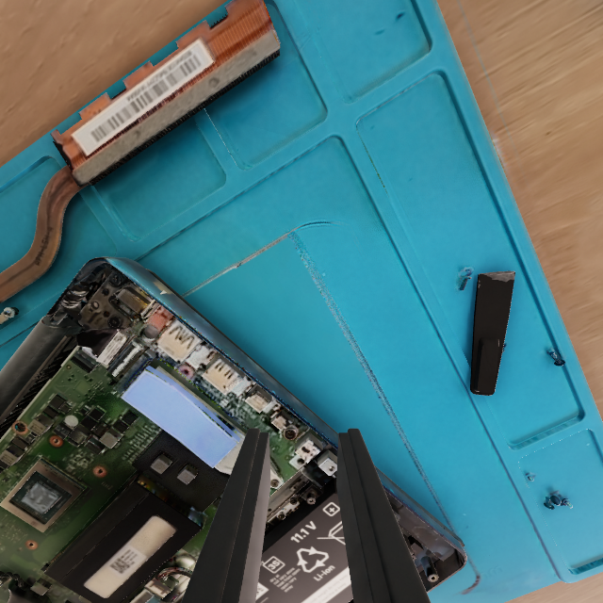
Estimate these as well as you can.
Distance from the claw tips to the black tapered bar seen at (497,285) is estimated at 4 inches.
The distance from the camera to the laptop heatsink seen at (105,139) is 4 inches.
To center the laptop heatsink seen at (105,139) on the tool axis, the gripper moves 3 inches to the left and 4 inches up.
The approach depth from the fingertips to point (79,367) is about 1 inch.
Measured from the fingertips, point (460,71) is 6 inches away.
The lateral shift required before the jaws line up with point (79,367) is 4 inches to the left.
